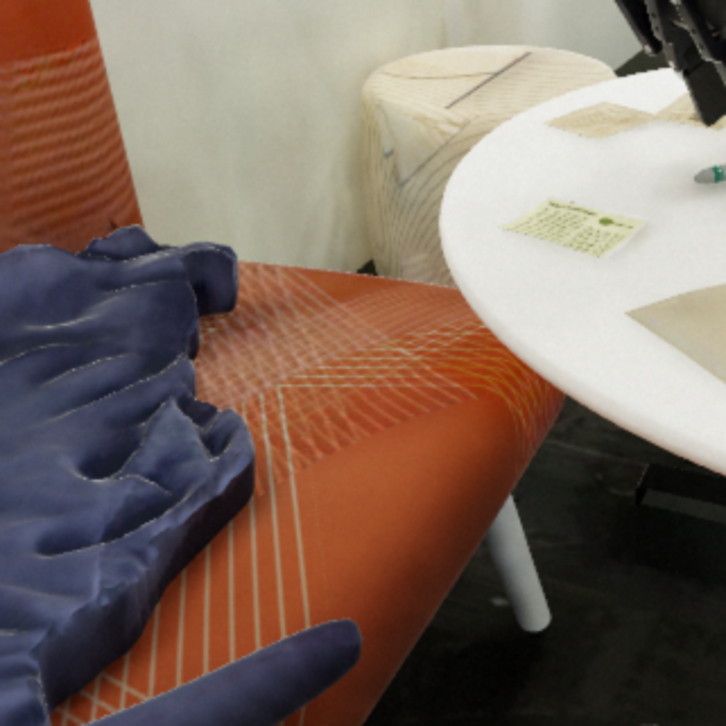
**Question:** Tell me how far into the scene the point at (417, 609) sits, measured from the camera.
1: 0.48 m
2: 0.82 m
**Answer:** 2

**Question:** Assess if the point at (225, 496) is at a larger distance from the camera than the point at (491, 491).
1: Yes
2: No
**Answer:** 2

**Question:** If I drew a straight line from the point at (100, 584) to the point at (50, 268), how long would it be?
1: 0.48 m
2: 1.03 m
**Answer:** 1

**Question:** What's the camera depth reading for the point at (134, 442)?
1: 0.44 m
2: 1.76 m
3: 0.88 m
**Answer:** 3

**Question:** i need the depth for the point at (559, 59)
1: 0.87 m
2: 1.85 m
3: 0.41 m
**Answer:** 2

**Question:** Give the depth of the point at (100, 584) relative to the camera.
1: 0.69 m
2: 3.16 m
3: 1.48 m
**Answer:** 1

